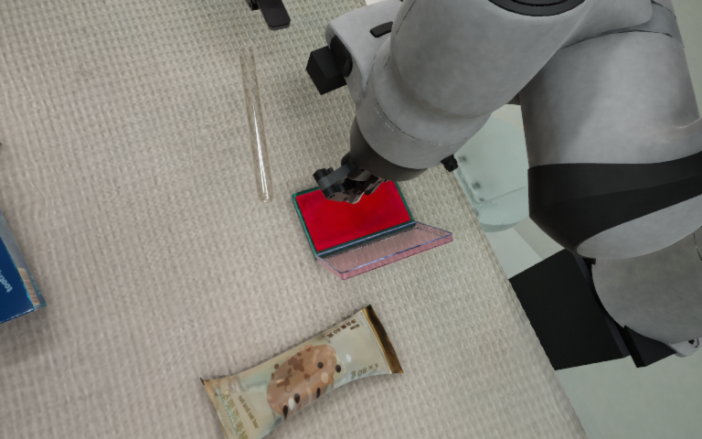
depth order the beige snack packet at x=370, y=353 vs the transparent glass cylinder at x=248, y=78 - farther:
the transparent glass cylinder
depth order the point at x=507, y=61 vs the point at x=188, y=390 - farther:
the point at x=188, y=390
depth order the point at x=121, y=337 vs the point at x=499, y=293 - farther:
the point at x=499, y=293
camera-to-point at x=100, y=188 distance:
0.588m
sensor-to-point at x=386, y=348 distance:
0.578m
